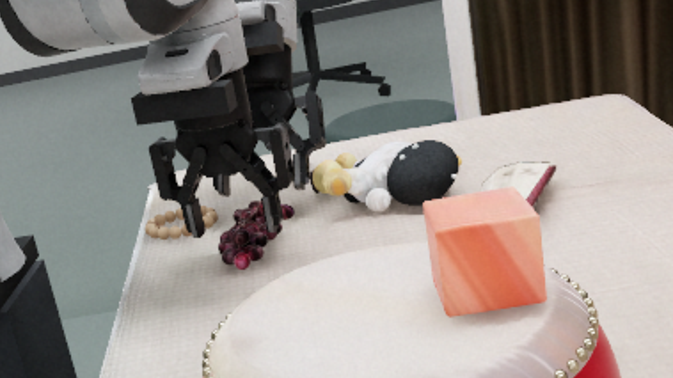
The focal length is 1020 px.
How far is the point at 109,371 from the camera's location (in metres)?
0.834

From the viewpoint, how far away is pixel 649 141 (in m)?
1.178

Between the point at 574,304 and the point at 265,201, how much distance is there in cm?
48.5

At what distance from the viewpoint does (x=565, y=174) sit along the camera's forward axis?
1.117 metres

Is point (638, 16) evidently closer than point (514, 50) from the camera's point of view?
Yes

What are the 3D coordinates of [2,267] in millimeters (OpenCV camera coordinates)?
(-349, 81, 1031)

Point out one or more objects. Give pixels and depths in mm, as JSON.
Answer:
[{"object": "orange red block", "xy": [478, 247], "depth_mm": 534}]

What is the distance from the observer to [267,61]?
1113 millimetres

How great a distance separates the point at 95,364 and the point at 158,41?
5.249 ft

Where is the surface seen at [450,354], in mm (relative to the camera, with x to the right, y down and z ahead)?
(56, 82, 509)

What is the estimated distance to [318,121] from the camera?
43.62 inches

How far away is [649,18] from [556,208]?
0.544 meters

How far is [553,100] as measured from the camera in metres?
1.594

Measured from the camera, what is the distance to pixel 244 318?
1.915 feet

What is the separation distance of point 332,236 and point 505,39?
2.199ft

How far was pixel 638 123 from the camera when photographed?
1245 millimetres

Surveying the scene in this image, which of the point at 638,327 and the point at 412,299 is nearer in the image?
the point at 412,299

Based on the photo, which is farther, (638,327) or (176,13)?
(176,13)
